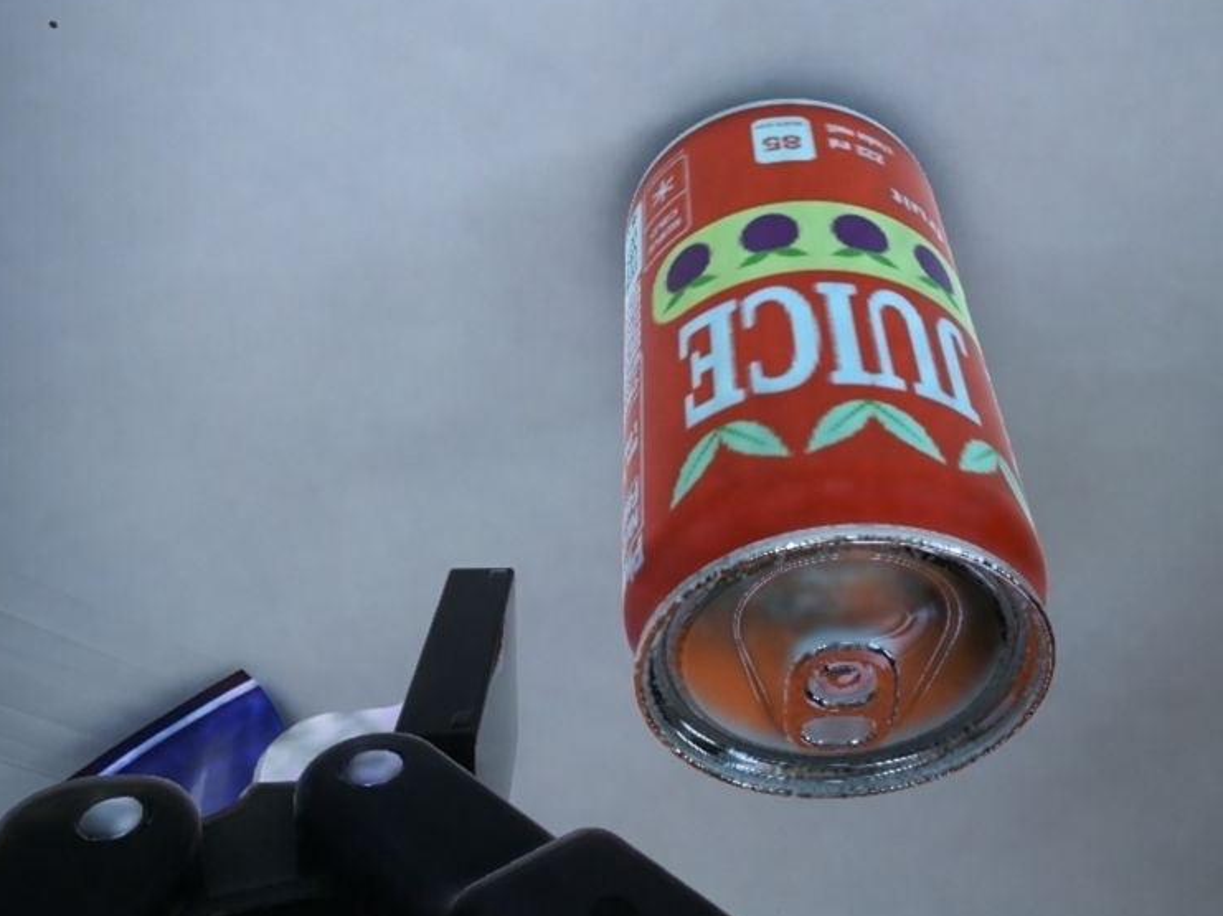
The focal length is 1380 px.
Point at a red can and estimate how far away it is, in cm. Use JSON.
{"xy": [842, 618], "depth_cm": 17.0}
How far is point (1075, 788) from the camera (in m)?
0.38
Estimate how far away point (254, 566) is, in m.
0.31
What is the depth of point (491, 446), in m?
0.29
